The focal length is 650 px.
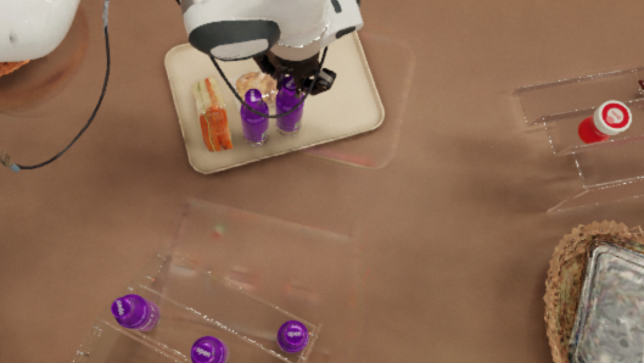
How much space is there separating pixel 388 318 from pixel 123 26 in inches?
29.83

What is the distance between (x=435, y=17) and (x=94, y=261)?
80.9cm

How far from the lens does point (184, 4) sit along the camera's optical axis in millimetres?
747

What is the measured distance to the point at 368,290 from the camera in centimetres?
116.3

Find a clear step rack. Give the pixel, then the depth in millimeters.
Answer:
(640, 145), 1106 millimeters

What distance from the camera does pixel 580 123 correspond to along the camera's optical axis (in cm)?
116.9

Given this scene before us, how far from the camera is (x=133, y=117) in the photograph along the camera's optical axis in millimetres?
1214

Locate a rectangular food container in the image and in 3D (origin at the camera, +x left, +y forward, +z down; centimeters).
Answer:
[636, 302], at (-52.7, 113.4, 20.4)

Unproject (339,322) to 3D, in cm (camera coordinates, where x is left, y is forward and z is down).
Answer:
(-2.9, 114.4, 24.6)

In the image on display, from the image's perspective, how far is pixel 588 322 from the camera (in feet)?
3.58

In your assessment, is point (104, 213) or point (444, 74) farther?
point (444, 74)

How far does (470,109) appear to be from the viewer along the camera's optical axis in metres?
1.27

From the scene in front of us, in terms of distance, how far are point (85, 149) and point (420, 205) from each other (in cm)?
63.3

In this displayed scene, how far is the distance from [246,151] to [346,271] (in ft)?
0.94

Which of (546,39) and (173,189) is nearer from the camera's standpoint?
(173,189)

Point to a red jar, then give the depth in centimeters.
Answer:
[605, 122], 108.9 centimeters

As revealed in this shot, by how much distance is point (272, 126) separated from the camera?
1.23 metres

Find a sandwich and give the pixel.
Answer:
(217,110)

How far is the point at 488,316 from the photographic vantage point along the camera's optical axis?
116.7cm

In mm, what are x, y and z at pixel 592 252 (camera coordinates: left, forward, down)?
(-448, 1116, 118)

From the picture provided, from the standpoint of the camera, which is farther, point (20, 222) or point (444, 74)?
point (444, 74)
